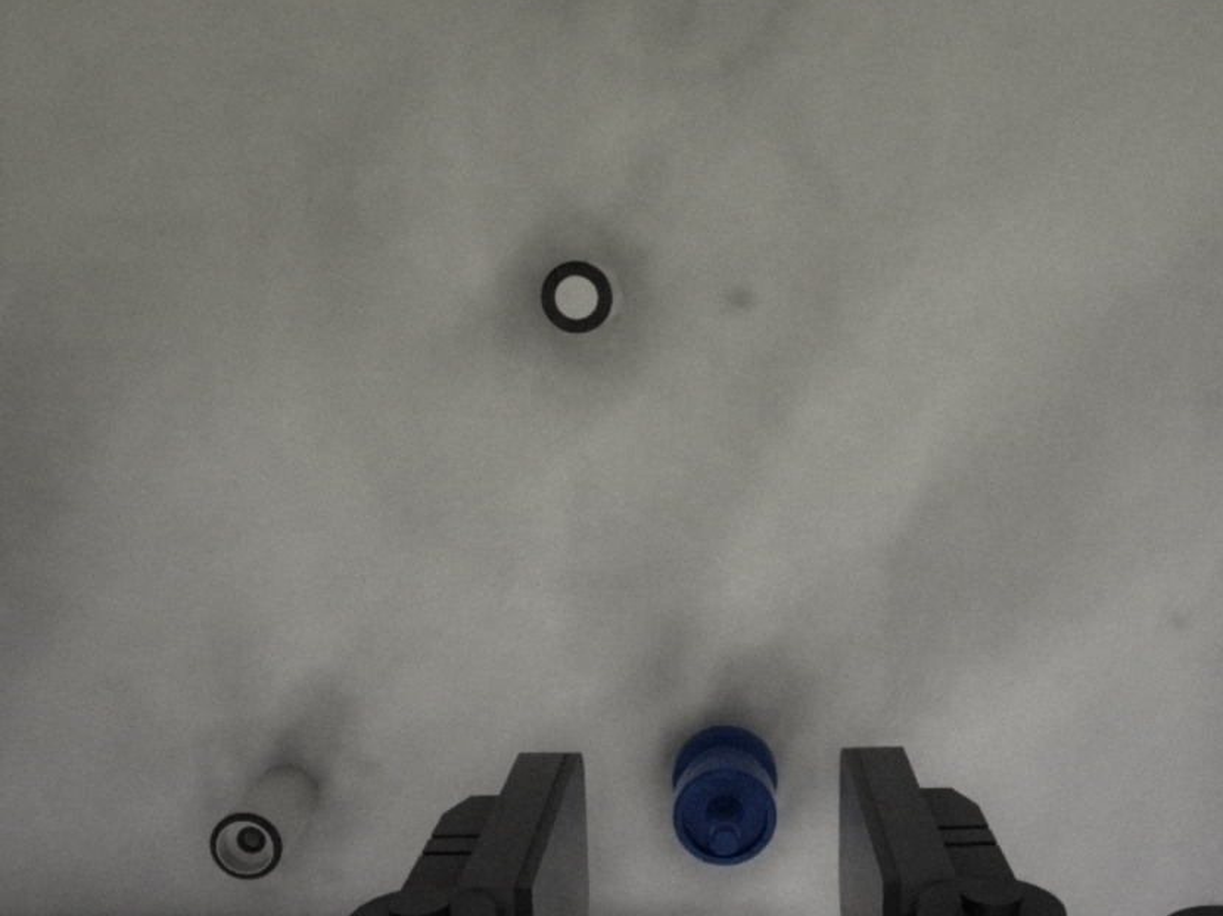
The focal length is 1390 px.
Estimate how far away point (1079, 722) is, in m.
0.18
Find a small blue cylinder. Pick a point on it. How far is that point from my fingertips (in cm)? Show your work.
Where the fingertips would meet: at (713, 854), depth ≈ 15.2 cm
Small blue cylinder: at (725, 787), depth ≈ 16.6 cm
Forward = object depth − fingertip depth = 16.6 − 15.2 = 1.4 cm
Right of the fingertips ≈ 0.1 cm
Down from the fingertips ≈ -0.5 cm
Distance = √(forward² + right² + down²) = √(1.4² + 0.1² + (-0.5)²) = 1.5 cm
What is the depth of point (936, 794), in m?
0.15
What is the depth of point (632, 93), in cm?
16.1
